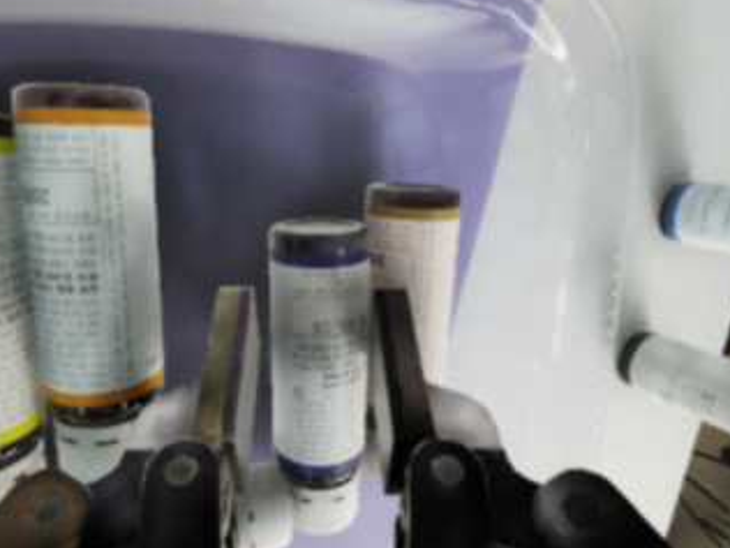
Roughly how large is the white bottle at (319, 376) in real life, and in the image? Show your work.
Real size ≈ 6.4 cm
Endpoints: (319, 220), (319, 484)
Size in the image = 484 - 220 = 264 px
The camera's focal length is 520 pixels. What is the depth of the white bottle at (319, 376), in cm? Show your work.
Distance from the camera = focal length * real size / size in the image = 520 * 6.4 / 264 = 12.6 cm
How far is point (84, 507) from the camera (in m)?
0.077
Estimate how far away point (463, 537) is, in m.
0.074
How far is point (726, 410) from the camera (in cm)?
17.3
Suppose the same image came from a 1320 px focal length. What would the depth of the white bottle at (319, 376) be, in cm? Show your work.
Distance from the camera = focal length * real size / size in the image = 1320 * 6.4 / 264 = 32.0 cm
